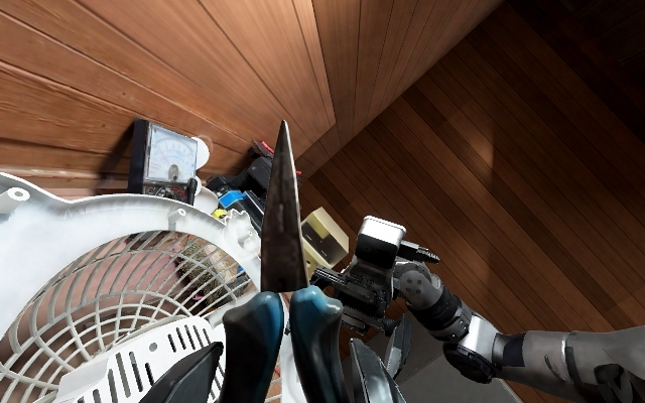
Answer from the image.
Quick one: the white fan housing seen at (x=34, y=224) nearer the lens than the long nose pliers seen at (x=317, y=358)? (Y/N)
N
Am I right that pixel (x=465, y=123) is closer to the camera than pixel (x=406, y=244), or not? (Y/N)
N
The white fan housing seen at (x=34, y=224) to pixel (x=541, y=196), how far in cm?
198.2
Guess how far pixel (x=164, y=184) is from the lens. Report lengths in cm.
32.7
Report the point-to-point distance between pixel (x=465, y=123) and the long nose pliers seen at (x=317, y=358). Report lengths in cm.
172.7
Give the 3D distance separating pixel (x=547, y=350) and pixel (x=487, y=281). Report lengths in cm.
150.6
